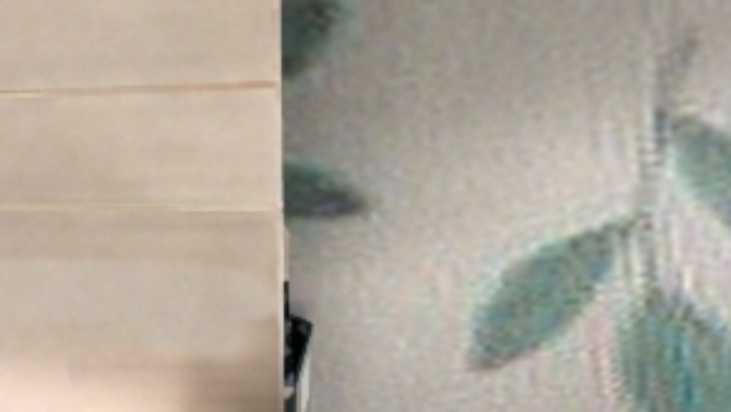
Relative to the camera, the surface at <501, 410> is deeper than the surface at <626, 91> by 1.7 in.
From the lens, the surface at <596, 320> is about 7.9 in away.
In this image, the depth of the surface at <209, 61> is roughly 4.8 in.
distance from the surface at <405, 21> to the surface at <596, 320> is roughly 2.4 in
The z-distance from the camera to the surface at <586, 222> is 7.4 in.
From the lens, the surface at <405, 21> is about 6.5 in away.
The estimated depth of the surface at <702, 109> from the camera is 6.9 in.
